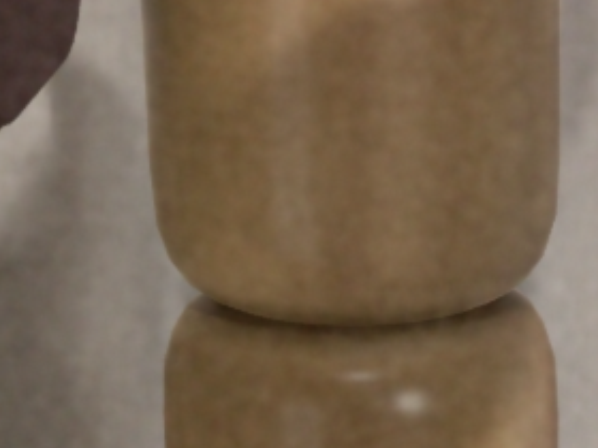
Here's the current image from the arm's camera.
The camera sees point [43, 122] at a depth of 0.207 m.
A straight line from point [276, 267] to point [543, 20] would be 0.039 m long.
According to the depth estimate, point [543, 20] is 0.165 m from the camera.
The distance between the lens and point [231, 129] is 0.161 m.
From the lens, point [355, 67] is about 0.155 m away.
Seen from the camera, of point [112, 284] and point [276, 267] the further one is point [112, 284].
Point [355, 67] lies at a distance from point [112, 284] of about 0.069 m.
